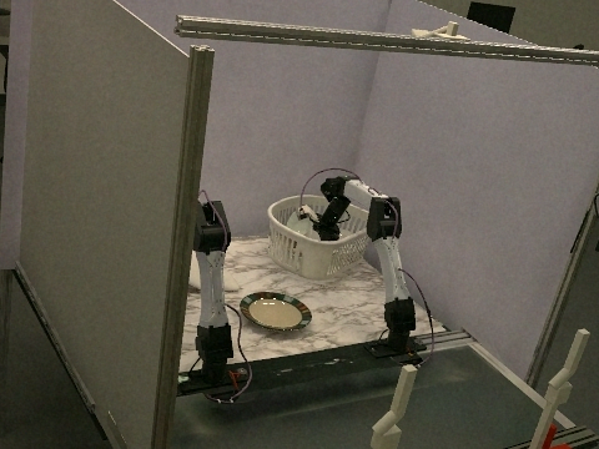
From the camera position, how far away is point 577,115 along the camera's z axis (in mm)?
2240

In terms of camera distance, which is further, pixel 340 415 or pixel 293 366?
pixel 293 366

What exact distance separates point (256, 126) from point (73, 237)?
0.94m

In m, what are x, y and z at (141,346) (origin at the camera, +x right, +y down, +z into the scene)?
(-0.326, 0.251, 1.694)

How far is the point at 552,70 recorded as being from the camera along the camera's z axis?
230.1cm

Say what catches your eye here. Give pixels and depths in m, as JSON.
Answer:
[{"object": "white laundry basket", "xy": [311, 266], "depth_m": 2.727}, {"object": "beige plate", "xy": [267, 313], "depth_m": 2.477}]

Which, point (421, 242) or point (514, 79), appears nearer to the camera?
point (514, 79)

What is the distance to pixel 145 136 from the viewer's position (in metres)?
1.58

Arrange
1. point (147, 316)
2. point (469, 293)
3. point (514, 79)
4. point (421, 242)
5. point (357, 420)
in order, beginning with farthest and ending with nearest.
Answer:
point (421, 242), point (469, 293), point (514, 79), point (357, 420), point (147, 316)

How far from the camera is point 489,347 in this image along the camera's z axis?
256.4 centimetres

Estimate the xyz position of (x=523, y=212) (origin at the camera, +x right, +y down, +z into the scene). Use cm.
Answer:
(67.0, -3.5, 242.0)

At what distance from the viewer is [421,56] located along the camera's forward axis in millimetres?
2755

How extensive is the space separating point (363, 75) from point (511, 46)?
1.24 m

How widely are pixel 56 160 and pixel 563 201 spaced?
4.588 ft

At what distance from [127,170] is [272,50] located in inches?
45.88

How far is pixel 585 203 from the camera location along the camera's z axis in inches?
87.92

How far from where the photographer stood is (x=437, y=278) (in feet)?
9.02

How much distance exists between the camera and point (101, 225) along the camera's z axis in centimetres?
186.5
